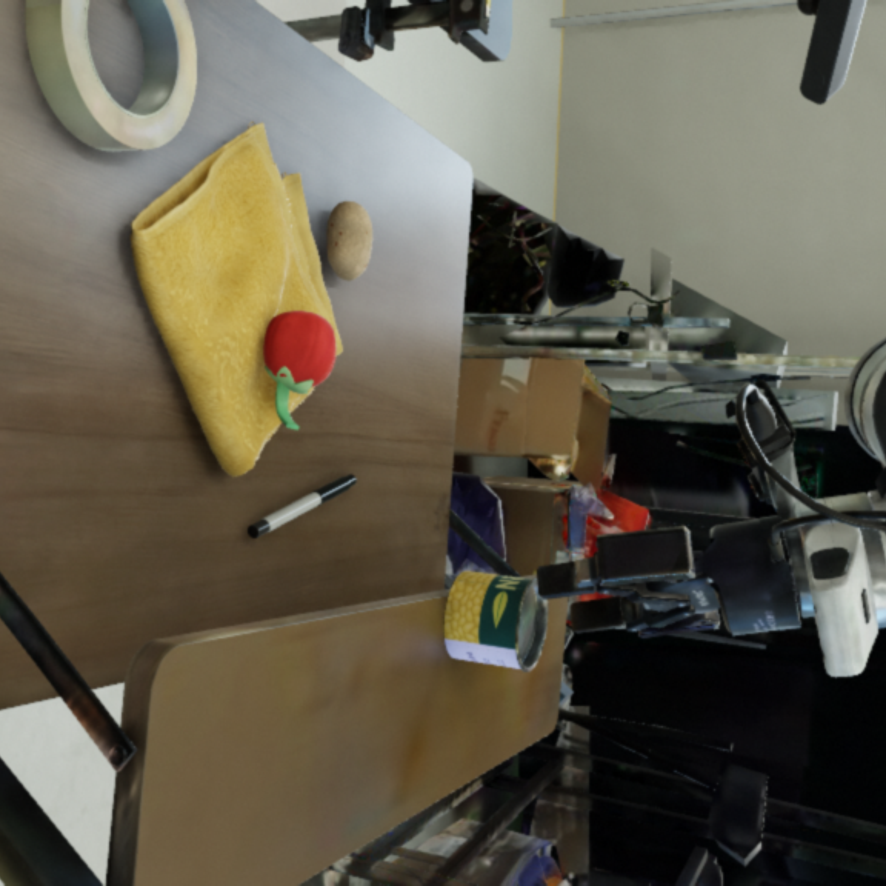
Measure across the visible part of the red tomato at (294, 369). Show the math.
True size ≈ 4.3 cm
Edges: (266, 369), (331, 369)
Apparent size = 331 - 266 = 65 px
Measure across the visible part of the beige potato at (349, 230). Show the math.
True size ≈ 6.0 cm
Edges: (349, 201), (349, 281)
Apparent size = 281 - 201 = 80 px
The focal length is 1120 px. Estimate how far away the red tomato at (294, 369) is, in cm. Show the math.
Distance = focal length · true size / apparent size = 1120 · 4.3 / 65 = 74.1 cm
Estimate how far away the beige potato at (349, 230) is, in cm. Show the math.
Distance = focal length · true size / apparent size = 1120 · 6.0 / 80 = 84.0 cm
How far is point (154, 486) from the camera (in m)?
0.687
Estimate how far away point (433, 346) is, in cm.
105.8
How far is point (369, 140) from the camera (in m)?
0.920
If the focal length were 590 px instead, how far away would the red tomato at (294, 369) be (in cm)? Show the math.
Distance = focal length · true size / apparent size = 590 · 4.3 / 65 = 39.0 cm
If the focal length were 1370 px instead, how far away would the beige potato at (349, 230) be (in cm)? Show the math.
Distance = focal length · true size / apparent size = 1370 · 6.0 / 80 = 102.8 cm
